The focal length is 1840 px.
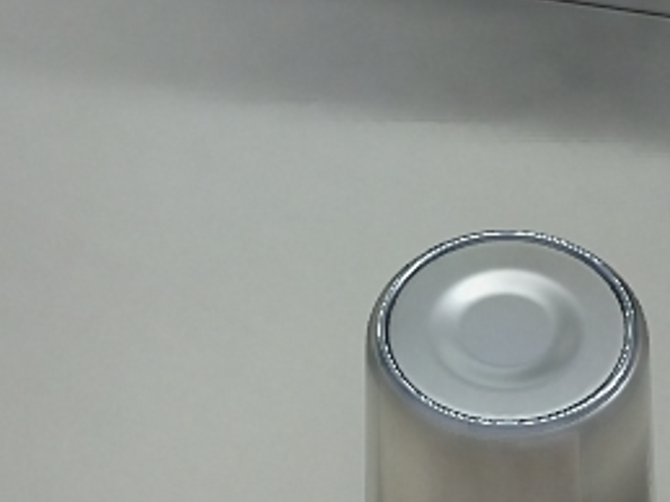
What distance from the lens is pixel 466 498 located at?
30.2 centimetres

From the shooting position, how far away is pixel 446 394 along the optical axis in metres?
0.297

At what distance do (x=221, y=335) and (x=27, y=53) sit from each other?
0.407 feet

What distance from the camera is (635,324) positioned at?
0.303m

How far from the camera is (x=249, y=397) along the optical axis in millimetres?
438

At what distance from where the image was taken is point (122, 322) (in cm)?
45.7

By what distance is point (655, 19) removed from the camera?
513mm

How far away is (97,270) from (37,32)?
0.097 m

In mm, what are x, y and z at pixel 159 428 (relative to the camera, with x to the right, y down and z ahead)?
(-41, 42, 434)

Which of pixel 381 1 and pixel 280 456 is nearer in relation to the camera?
pixel 280 456

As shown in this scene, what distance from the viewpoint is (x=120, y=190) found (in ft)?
1.598

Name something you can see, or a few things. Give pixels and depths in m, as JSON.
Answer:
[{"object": "silver metal cup", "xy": [477, 477], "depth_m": 0.297}]

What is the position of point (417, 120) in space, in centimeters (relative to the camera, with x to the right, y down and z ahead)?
(2.2, -3.5, 49.5)

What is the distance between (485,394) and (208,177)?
204 mm

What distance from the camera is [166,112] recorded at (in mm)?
505

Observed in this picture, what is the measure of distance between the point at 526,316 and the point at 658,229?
0.533 feet
